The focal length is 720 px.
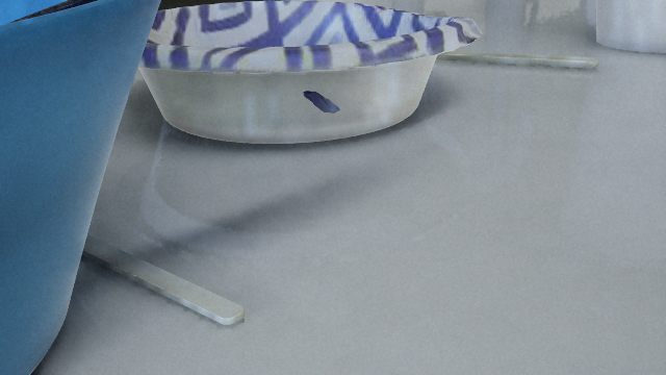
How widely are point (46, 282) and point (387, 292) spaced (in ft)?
0.229

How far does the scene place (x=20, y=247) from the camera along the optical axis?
0.341ft

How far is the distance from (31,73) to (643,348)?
11.3 centimetres

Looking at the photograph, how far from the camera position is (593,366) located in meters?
0.129

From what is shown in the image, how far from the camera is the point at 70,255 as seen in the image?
12.7 centimetres

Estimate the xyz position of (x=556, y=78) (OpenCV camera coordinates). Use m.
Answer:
(0.101, -0.049, 0.326)

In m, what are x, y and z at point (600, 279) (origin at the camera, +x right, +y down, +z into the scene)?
(0.058, 0.020, 0.158)

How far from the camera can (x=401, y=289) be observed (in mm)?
157

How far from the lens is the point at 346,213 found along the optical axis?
0.642 ft

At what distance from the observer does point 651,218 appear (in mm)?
186

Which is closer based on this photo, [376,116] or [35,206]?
[35,206]

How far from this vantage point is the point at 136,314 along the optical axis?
15.1 cm

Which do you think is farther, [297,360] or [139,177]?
[139,177]

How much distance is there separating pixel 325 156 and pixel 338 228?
56mm

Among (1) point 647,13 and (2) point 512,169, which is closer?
(2) point 512,169

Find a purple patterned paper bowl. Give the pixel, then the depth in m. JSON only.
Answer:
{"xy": [343, 60], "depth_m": 0.219}

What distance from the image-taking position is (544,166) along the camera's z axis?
0.224 meters

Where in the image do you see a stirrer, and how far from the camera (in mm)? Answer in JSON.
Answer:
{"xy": [132, 264], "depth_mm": 166}
